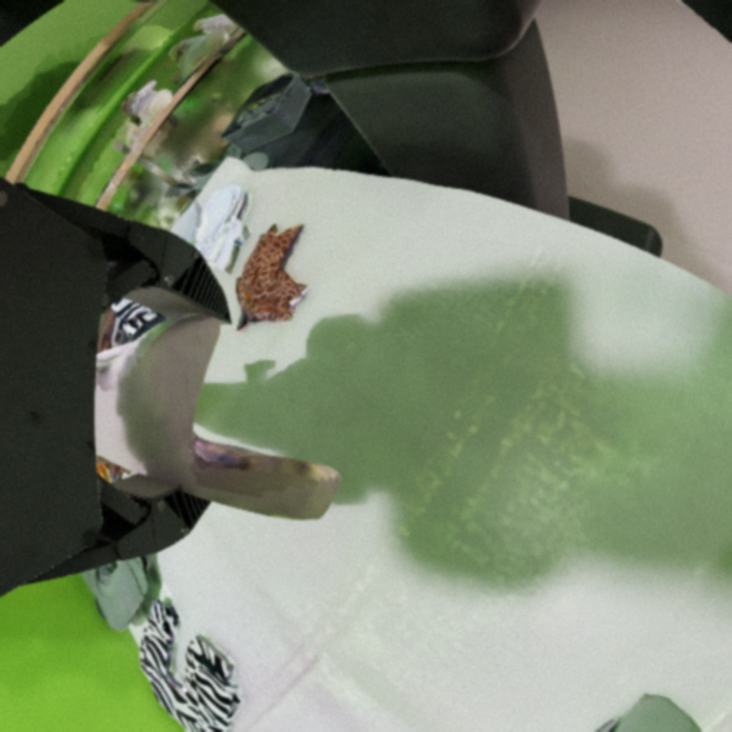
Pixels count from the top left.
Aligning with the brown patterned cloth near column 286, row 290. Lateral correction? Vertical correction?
0.1 cm to the right and 8.7 cm up, roughly.

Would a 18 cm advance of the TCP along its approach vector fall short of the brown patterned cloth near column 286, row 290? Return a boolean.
False

